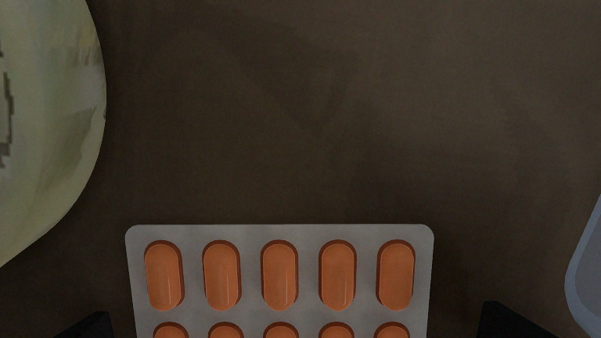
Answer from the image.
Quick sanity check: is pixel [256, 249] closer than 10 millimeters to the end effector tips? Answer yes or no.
No.

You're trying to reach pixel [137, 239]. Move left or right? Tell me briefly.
Left, that's it.

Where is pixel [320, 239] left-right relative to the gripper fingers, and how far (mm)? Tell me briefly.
6 millimeters to the right, more or less.

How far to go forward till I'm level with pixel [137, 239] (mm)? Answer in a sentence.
That'd be 6 millimeters.

